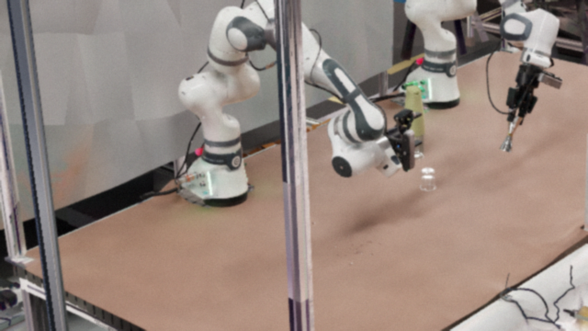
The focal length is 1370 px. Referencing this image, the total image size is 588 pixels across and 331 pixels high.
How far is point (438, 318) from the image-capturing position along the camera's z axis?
11.553ft

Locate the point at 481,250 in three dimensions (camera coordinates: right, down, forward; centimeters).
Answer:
(52.9, 23.9, 386.3)

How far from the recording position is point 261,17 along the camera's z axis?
3.816m

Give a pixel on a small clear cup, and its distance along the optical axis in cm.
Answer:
[431, 184], 424.8 cm

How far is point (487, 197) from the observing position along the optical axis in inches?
165.01

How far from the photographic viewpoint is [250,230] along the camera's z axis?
13.306 feet

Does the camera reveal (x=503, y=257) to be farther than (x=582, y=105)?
No

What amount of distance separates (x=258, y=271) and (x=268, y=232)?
0.822ft

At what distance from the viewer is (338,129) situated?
385.4 cm

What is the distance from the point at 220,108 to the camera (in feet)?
13.443

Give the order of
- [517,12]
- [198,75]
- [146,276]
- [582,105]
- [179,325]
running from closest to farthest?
[179,325] < [146,276] < [198,75] < [517,12] < [582,105]

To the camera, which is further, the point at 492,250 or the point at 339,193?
the point at 339,193

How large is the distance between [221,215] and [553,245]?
996 millimetres

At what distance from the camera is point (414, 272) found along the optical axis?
376.0 cm

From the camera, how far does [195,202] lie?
167.97 inches

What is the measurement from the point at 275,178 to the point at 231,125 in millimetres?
335

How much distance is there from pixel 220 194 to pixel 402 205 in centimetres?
55.5

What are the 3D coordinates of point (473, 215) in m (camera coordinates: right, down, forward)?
(0.533, 0.149, 4.076)
